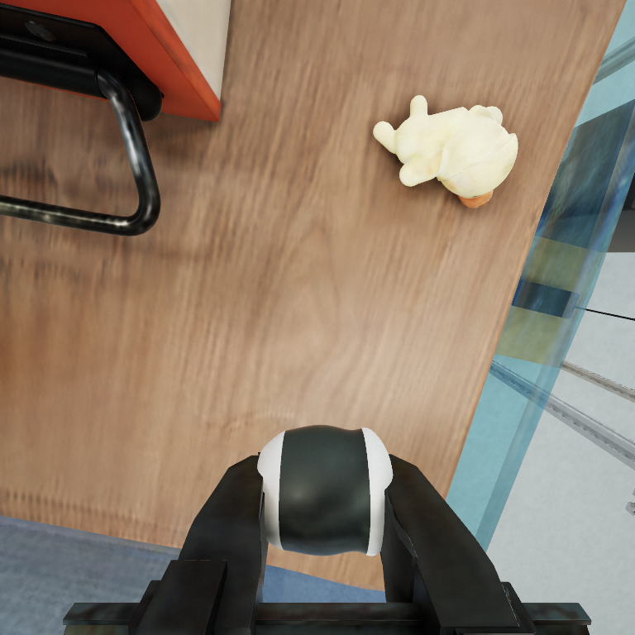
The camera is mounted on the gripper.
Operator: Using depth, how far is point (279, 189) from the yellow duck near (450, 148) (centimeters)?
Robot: 8.4 cm.
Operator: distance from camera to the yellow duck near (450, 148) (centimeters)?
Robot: 14.4 cm.
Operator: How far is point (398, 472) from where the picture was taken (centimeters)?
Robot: 8.9 cm.
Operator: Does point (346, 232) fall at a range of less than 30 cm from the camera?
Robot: Yes.
